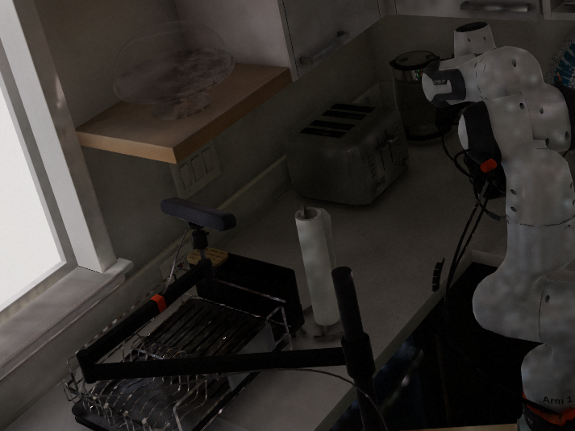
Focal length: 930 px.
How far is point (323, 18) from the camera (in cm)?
225.1
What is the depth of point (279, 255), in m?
2.45
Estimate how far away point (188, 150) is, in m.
1.96
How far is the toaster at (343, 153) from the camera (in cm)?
264.2
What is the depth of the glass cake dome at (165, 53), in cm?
203.4
